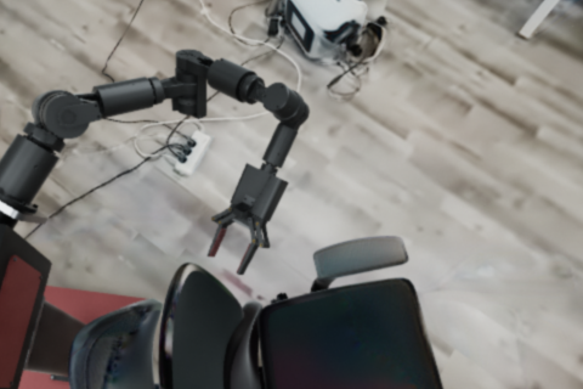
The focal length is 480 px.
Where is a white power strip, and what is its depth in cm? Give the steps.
Location: (184, 162)
Endpoints: (181, 171), (203, 133)
Size in pixels = √((203 − 181)² + (171 − 133)²) = 44 px
True size ≈ 20.0 cm
Distance from the camera = focal length × true size ÷ size in pixels = 480 × 20.0 ÷ 44 = 218.2 cm
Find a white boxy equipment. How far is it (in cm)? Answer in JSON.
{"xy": [309, 3], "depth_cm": 221.4}
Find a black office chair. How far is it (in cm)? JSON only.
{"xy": [362, 371], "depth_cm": 137.7}
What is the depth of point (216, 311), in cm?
112.8
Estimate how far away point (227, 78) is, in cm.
105.2
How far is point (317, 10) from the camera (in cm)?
219.8
